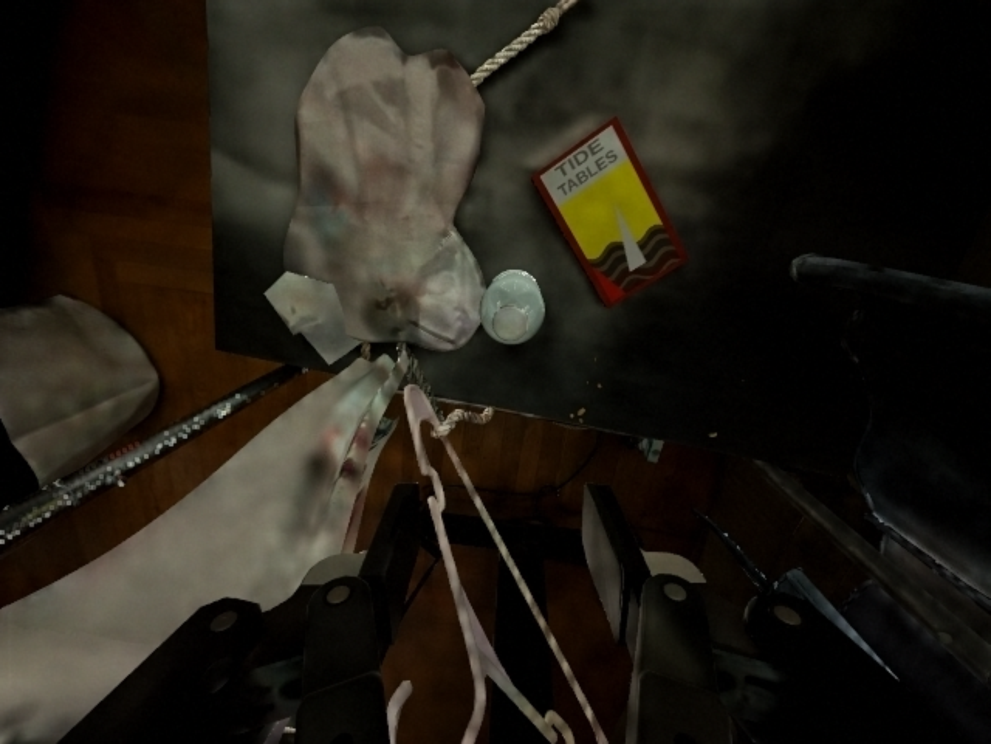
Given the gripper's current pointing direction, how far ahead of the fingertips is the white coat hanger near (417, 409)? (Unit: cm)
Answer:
The white coat hanger near (417, 409): 24.8 cm.
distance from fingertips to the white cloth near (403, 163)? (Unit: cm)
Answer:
About 42.4 cm from the white cloth near (403, 163).
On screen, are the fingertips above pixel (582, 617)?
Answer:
Yes.
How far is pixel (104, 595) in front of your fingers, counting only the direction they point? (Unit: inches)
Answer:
2.2 in or so.
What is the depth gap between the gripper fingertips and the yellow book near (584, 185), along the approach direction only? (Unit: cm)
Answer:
38.8 cm ahead.
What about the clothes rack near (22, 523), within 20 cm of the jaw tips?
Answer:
No.
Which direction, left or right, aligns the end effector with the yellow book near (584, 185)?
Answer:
Should be right.
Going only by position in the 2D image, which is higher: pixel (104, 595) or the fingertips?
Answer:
In the 2D image, the fingertips appear higher than pixel (104, 595).
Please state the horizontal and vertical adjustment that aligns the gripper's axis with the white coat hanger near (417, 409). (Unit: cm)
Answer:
It's 7.7 cm left and 7.1 cm down.
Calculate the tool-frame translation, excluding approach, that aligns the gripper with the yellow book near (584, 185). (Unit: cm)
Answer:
Move 9.8 cm right and 14.4 cm up.
